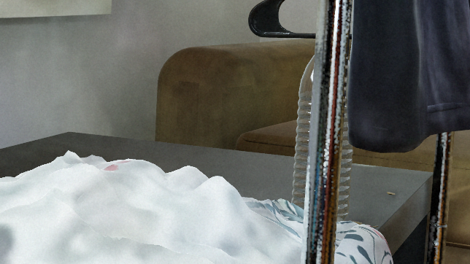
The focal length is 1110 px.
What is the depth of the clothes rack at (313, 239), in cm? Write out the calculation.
Physical size ≈ 2.3 cm
Opposite edges: (314, 52), (348, 55)
Size in the image = √((348 − 314)² + (55 − 52)²) = 34 px
Distance from the camera = focal length × physical size / size in the image = 1110 × 2.3 / 34 = 75.1 cm
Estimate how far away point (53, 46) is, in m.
1.960
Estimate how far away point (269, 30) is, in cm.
140.8
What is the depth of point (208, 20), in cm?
257.7
